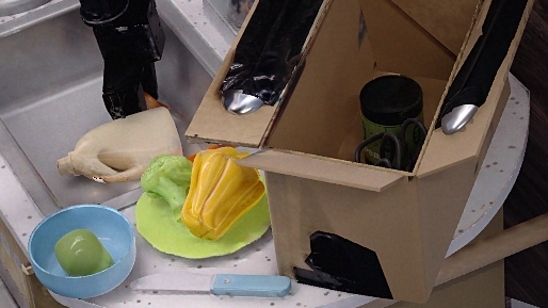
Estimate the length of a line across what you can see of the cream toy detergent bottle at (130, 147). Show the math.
Actual span ≈ 9.7 cm
Edge pixels: (58, 170), (177, 133)
Span in pixels = sqrt((177 - 58)^2 + (170 - 133)^2) = 125 px
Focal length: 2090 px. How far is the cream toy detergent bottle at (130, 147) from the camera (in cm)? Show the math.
Distance from the camera = focal length * actual span / span in pixels = 2090 * 9.7 / 125 = 162.2 cm
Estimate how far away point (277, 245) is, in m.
1.432
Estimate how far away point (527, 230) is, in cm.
160.3
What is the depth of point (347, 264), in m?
1.418
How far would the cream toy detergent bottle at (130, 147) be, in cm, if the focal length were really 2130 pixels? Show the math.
Distance from the camera = focal length * actual span / span in pixels = 2130 * 9.7 / 125 = 165.3 cm
